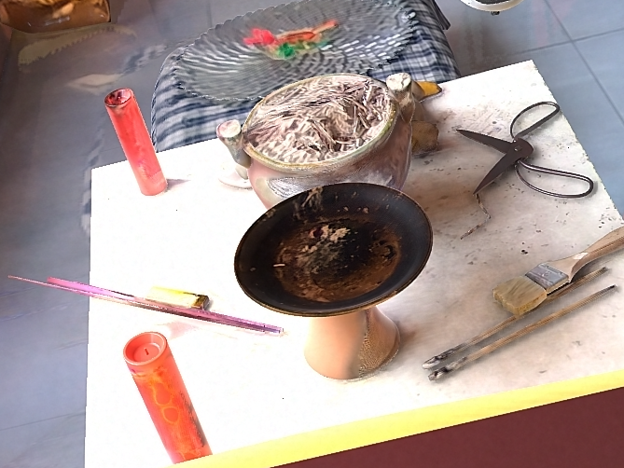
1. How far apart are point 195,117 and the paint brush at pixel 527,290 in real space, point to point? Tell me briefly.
Close to 1.04 metres.
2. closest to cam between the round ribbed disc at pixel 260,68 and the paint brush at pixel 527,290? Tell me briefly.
The paint brush, I think.
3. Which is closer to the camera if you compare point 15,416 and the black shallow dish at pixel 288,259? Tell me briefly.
Looks like the black shallow dish at pixel 288,259.
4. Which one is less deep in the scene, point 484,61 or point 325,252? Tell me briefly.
The closer one is point 325,252.
